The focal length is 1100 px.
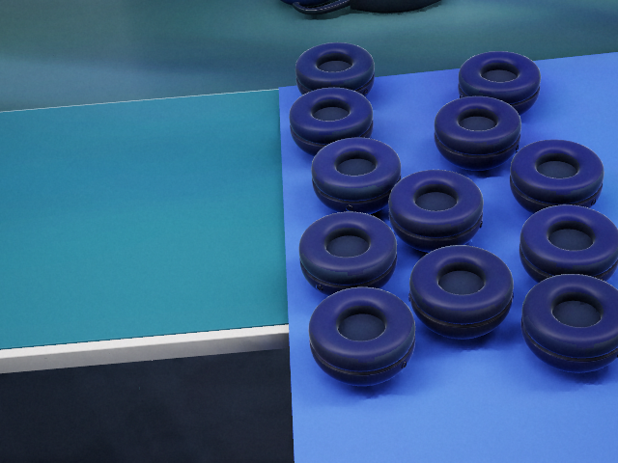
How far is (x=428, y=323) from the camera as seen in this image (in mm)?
851

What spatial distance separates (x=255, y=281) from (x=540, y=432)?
0.280 metres

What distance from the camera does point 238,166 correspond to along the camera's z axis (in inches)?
42.16

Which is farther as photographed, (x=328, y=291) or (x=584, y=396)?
(x=328, y=291)

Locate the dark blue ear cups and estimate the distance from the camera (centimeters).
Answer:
(349, 340), 81.0 centimeters

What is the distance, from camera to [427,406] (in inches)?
32.07

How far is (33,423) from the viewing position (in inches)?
72.27

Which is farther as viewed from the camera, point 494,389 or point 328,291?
point 328,291

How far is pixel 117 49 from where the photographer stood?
127.3 cm

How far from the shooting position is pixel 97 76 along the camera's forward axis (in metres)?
1.229

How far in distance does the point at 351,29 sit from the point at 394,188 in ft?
1.246

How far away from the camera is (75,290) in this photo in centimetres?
94.7

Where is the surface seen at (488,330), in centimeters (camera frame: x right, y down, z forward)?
(13.8, 7.6, 84.6)

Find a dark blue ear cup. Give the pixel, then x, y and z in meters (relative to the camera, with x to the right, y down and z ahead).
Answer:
[470,298], at (0.123, 0.051, 0.836)

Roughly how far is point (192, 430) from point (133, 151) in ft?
2.657

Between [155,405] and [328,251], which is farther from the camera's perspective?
[155,405]

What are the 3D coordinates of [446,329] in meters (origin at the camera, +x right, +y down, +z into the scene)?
(0.106, 0.075, 0.843)

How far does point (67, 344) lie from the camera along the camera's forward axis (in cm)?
89.9

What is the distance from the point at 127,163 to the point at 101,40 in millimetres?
265
